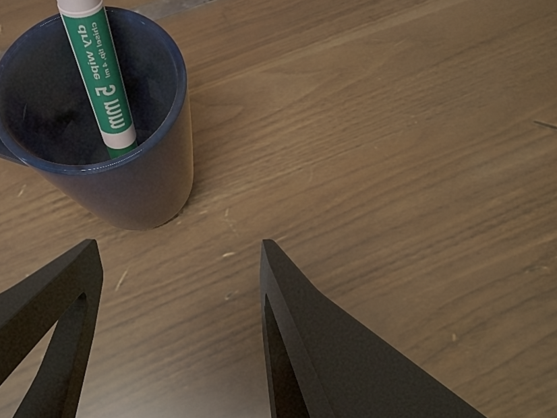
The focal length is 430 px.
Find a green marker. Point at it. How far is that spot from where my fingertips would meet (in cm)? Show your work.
Where the fingertips would meet: at (180, 256), depth ≈ 11.9 cm
Green marker: at (105, 89), depth ≈ 19.7 cm
Forward = object depth - fingertip depth = 19.7 - 11.9 = 7.8 cm
Right of the fingertips ≈ -4.3 cm
Down from the fingertips ≈ -6.8 cm
Total distance = sqrt(forward^2 + right^2 + down^2) = sqrt(7.8^2 + (-4.3)^2 + (-6.8)^2) = 11.2 cm
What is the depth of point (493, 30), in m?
0.303
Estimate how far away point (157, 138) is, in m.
0.163
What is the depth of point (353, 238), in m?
0.254
